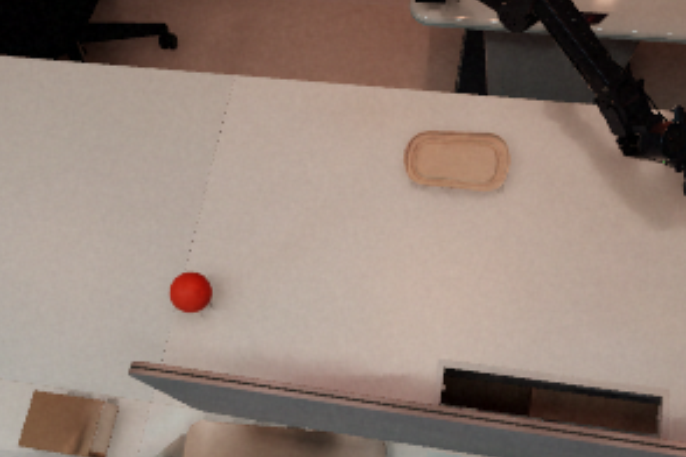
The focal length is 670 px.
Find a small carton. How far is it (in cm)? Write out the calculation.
Pixel: (43, 430)
Edges: (25, 417), (111, 431)
Span in pixels = √((111 − 25)² + (431 − 417)²) = 87 px
True span ≈ 14.5 cm
Depth = focal length × true span ÷ span in pixels = 670 × 14.5 ÷ 87 = 111.7 cm
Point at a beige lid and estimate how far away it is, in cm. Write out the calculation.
Pixel: (456, 159)
Edges: (403, 155), (510, 164)
Span in pixels = √((510 − 403)² + (164 − 155)²) = 107 px
True span ≈ 20.7 cm
Depth = focal length × true span ÷ span in pixels = 670 × 20.7 ÷ 107 = 129.6 cm
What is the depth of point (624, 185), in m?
1.26
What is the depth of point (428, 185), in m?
1.28
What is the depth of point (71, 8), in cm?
193.2
